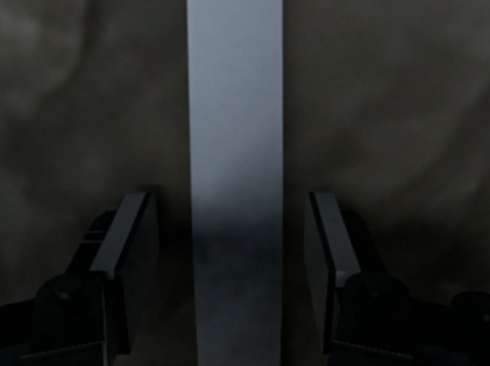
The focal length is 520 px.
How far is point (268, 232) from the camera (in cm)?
14.7
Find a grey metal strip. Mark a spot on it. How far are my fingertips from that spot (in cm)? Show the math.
Where the fingertips would meet: at (230, 231), depth ≈ 14.0 cm
Grey metal strip: at (232, 245), depth ≈ 14.8 cm
Forward = object depth - fingertip depth = 14.8 - 14.0 = 0.8 cm
Right of the fingertips ≈ 0.0 cm
Down from the fingertips ≈ 0.6 cm
Total distance = sqrt(forward^2 + right^2 + down^2) = sqrt(0.8^2 + 0.0^2 + 0.6^2) = 1.0 cm
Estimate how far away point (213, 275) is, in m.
0.152
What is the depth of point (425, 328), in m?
0.096
